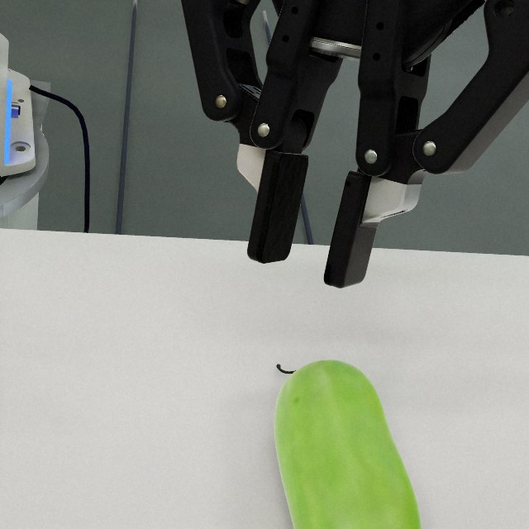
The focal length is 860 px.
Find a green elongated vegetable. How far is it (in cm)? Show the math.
Pixel: (345, 408)
Opposite edges: (277, 459), (393, 438)
Apparent size = √((393 − 277)² + (459 − 438)²) = 118 px
Actual size ≈ 5.0 cm
Distance = focal length × actual size / apparent size = 860 × 5.0 / 118 = 36.4 cm
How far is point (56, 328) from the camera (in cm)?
43.6
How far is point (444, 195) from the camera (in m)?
2.096
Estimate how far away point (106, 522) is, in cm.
35.7
